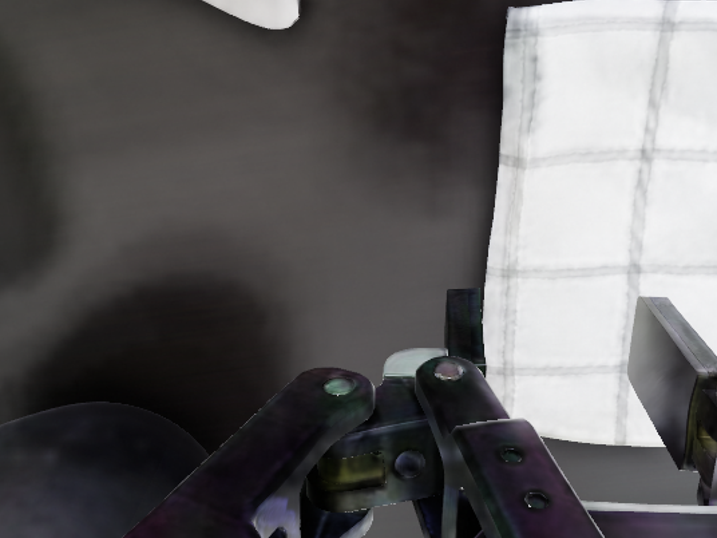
The end effector points straight at the spot at (x=95, y=66) after shifting 4.8 inches to the left and 2.2 inches up.
The end effector points straight at the spot at (x=91, y=430) after shifting 5.0 inches to the left and 1.7 inches down.
To be level with the spot at (x=91, y=430), the gripper must still advance 0.9 inches.
